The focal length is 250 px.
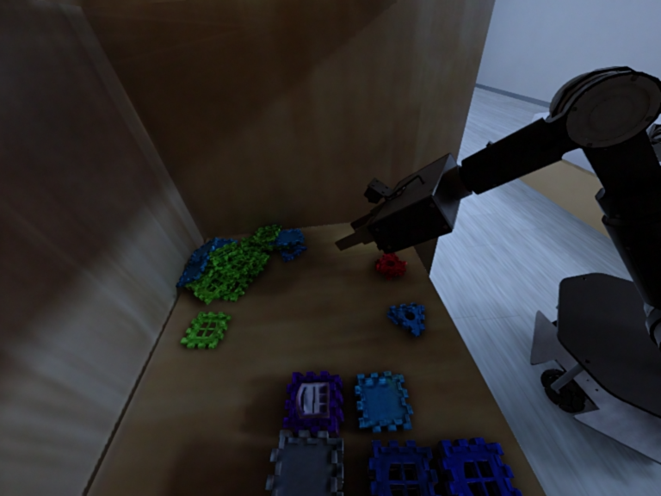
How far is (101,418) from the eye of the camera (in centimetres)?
25.4

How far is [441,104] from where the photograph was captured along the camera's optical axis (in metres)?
0.391

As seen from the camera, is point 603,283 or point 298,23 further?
point 603,283

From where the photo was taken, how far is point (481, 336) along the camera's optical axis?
113.5cm

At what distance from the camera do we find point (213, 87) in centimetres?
35.1

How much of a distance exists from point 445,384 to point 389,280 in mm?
157

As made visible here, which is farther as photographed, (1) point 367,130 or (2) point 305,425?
(1) point 367,130

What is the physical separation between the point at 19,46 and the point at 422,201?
15.37 inches

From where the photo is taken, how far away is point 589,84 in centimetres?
20.1

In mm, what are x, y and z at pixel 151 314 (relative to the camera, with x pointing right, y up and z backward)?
(-243, -91, -341)

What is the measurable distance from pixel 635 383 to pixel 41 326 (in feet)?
3.928

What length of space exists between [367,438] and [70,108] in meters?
0.450

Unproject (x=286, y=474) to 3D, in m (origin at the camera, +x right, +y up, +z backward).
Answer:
(-0.031, -0.159, -0.175)

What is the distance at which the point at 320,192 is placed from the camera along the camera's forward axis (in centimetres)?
46.7

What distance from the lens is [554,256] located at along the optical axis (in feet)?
4.866

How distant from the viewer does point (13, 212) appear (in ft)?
0.666

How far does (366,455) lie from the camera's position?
23.1cm

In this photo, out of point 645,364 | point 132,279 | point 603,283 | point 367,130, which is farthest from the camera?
point 603,283

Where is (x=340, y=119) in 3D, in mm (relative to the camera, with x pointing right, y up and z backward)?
(15, 201, -391)

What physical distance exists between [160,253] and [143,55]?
0.261m

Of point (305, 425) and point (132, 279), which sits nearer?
point (305, 425)

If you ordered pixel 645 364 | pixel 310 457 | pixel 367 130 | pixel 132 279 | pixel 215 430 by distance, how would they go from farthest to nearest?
pixel 645 364
pixel 367 130
pixel 132 279
pixel 215 430
pixel 310 457

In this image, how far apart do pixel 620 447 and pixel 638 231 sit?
1091mm
